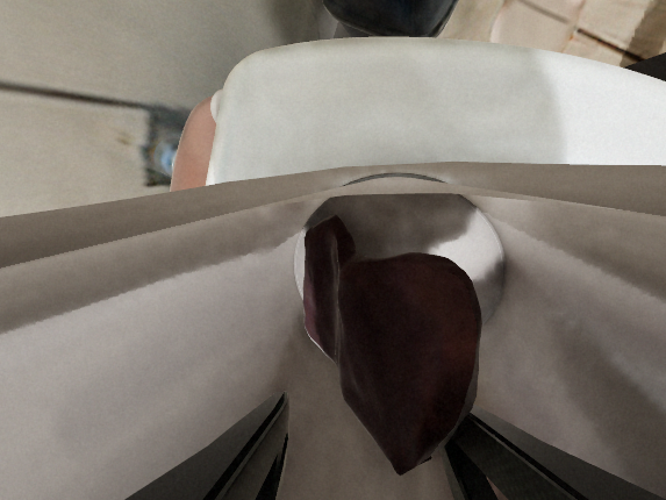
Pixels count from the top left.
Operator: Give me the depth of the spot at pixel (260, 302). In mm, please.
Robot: Close to 126 mm.
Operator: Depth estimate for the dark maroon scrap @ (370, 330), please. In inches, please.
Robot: Close to 2.8 in.
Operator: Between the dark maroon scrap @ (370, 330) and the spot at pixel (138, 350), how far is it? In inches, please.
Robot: Approximately 2.6 in.
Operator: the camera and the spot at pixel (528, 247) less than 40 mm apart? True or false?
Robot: False.
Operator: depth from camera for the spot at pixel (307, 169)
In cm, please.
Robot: The spot at pixel (307, 169) sits about 13.0 cm away.
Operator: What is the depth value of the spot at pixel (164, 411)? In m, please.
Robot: Approximately 0.081 m.
